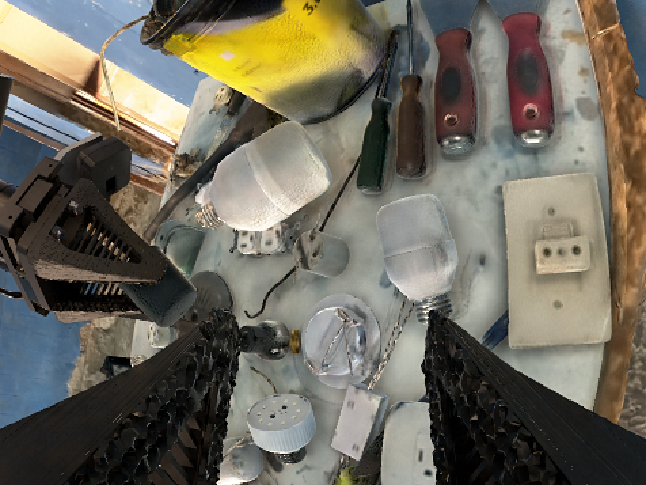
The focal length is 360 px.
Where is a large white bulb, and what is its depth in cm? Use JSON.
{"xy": [284, 160], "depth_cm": 28.8}
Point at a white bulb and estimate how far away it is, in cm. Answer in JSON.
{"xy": [433, 249], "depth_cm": 21.3}
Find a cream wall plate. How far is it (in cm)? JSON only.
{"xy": [557, 227], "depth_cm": 19.6}
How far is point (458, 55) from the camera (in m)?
0.272
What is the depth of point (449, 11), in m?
0.305
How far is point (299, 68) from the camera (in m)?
0.299
